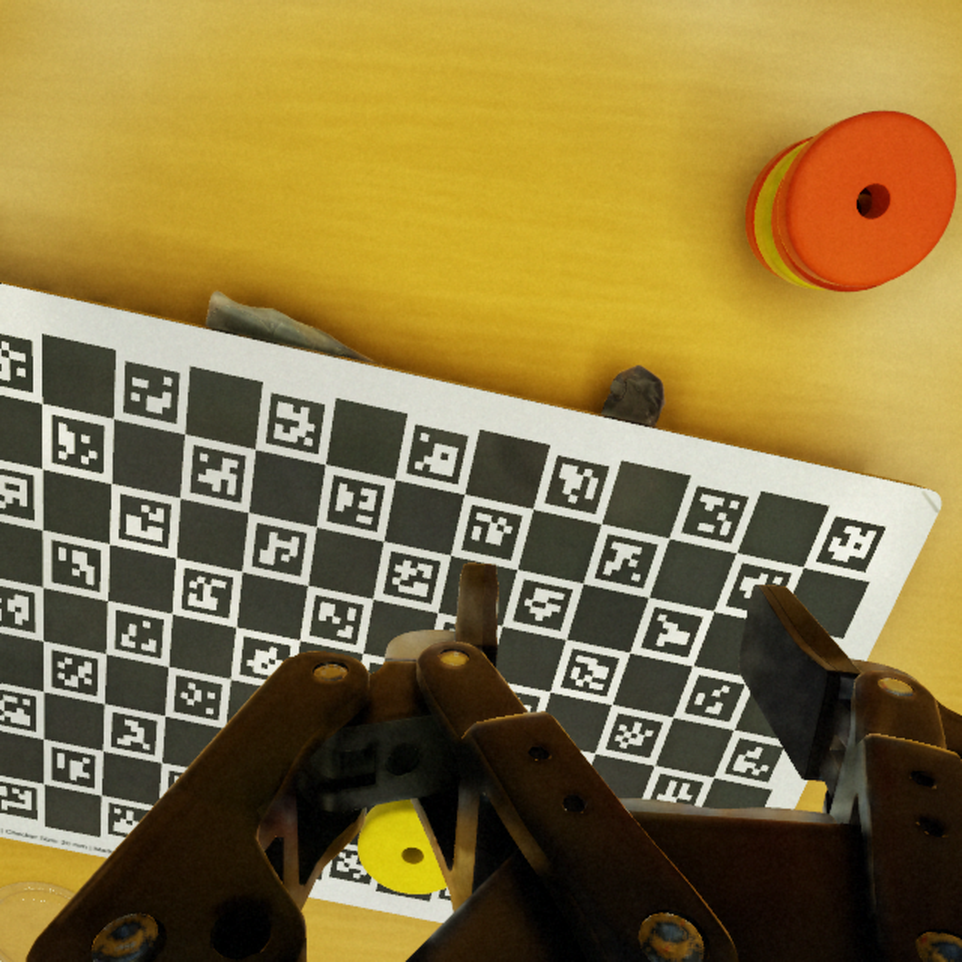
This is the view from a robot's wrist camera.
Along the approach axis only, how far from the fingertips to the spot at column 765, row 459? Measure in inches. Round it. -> Close to 2 in.
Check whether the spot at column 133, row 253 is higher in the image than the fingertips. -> Yes.
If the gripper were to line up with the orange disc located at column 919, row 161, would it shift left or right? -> I'd say right.
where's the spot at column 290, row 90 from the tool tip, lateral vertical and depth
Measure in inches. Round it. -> 3 in to the left, 5 in up and 3 in forward, gripper frame.
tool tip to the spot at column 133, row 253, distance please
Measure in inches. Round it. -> The gap is 7 in.
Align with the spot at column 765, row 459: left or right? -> Confirmed: right.
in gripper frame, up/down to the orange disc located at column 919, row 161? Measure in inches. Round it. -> 4 in up in the tool frame.
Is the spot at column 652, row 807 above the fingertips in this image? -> No.
